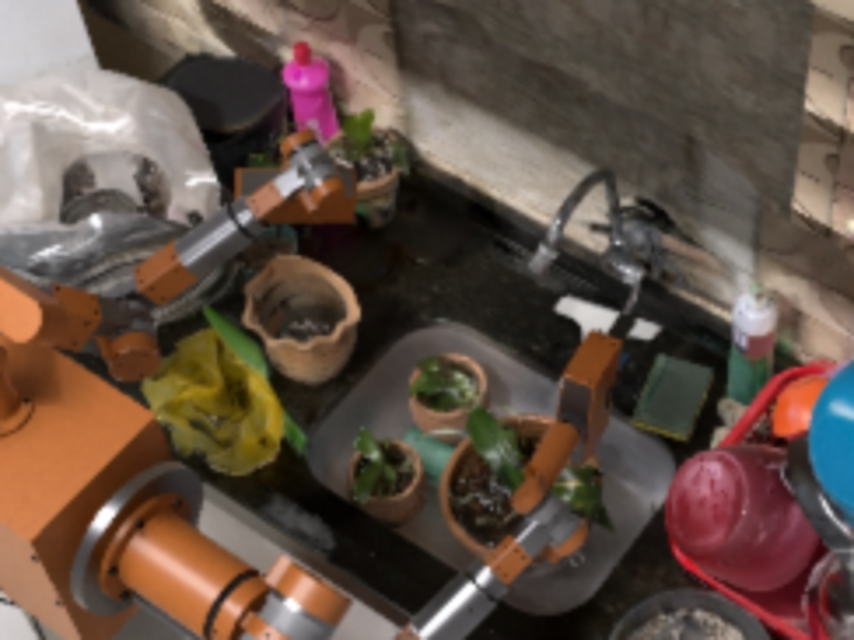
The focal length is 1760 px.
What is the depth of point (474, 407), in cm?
242.4
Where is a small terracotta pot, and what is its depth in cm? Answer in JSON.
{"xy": [397, 491], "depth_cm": 240.8}
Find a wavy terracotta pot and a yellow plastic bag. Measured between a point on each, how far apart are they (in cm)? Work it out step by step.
Wavy terracotta pot: at (285, 292), depth ≈ 245.5 cm
Yellow plastic bag: at (225, 417), depth ≈ 242.0 cm
Offset in the image plane ≈ 18.7 cm
Depth offset = 245.5 - 242.0 = 3.5 cm
Straight-line distance = √(offset in the image plane² + depth offset²) = √(18.7² + 3.5²) = 19.0 cm
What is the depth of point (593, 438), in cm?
223.1
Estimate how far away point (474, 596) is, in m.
2.05
